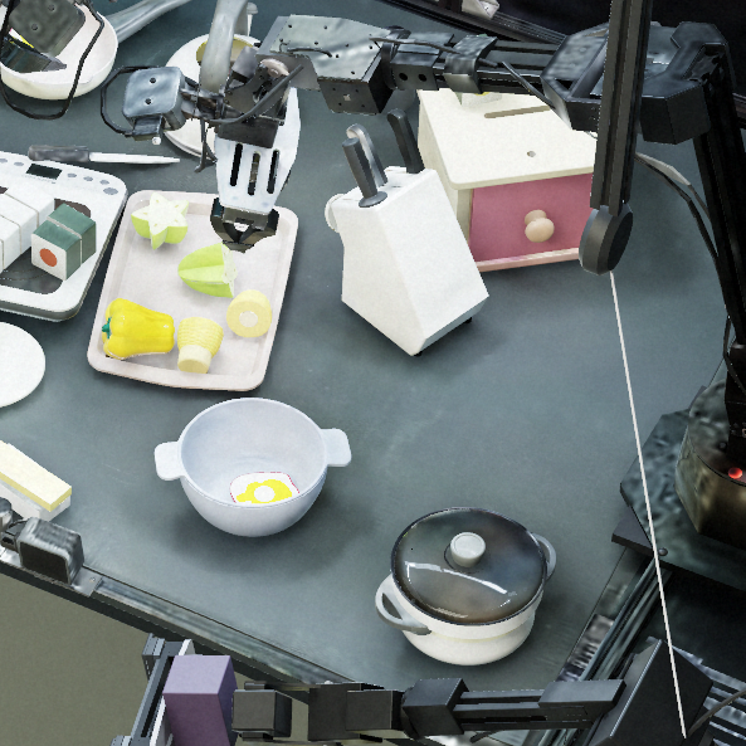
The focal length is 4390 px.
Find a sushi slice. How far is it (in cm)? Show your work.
Pixel: (59, 245)
Edge pixels: (31, 237), (80, 263)
Span in pixels = √((80 - 31)² + (263 - 237)²) = 55 px
Physical span ≈ 4.7 cm
Distance from the camera = focal length × physical span / span in pixels = 4390 × 4.7 / 55 = 375.1 cm
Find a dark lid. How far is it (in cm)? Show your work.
Pixel: (466, 570)
Edge pixels: (390, 566), (546, 566)
Span in pixels = 546 - 390 = 156 px
Physical span ≈ 12.1 cm
Distance from the camera = focal length × physical span / span in pixels = 4390 × 12.1 / 156 = 340.5 cm
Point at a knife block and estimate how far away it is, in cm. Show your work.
Pixel: (419, 263)
Edge pixels: (342, 287), (464, 236)
Span in pixels = √((464 - 342)² + (287 - 236)²) = 132 px
Physical span ≈ 11.5 cm
Distance from the camera = focal length × physical span / span in pixels = 4390 × 11.5 / 132 = 382.5 cm
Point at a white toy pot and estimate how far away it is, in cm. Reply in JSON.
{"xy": [433, 630], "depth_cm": 338.3}
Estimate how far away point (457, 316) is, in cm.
363.0
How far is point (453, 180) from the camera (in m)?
3.64
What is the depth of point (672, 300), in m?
3.70
